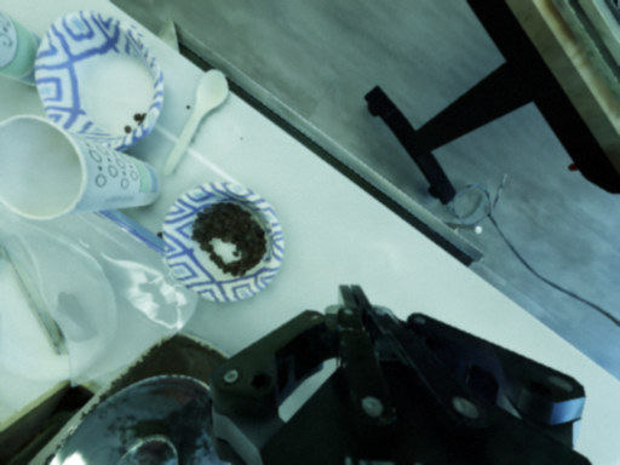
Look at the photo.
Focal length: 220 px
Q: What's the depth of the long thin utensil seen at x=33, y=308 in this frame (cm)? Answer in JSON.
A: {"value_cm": 30.9}
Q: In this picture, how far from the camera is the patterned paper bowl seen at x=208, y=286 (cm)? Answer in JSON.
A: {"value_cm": 28.7}
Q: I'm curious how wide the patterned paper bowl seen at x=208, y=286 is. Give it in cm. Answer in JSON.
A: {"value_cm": 14.9}
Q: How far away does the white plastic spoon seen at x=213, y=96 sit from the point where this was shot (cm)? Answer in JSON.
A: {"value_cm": 28.3}
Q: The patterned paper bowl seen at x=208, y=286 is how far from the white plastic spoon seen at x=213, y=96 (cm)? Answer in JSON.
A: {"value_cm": 24.7}
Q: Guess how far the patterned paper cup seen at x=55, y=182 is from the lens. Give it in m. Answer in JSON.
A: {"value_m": 0.233}
